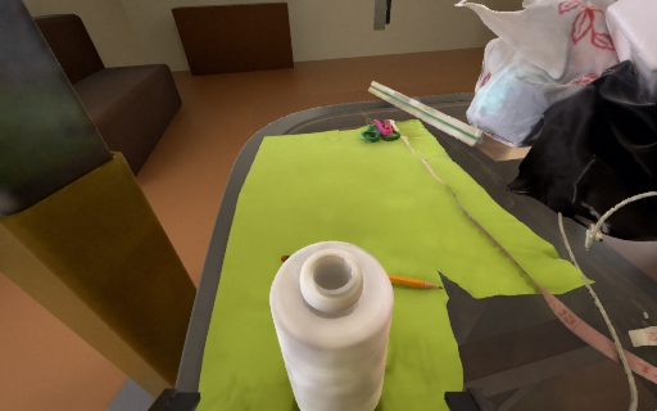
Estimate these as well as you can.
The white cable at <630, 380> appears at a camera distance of 173 millimetres.
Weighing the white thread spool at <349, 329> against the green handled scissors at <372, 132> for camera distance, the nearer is the white thread spool.
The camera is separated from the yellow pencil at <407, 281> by 234 millimetres.
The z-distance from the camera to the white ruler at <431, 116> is 512 millimetres.
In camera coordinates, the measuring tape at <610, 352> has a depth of 192 millimetres.
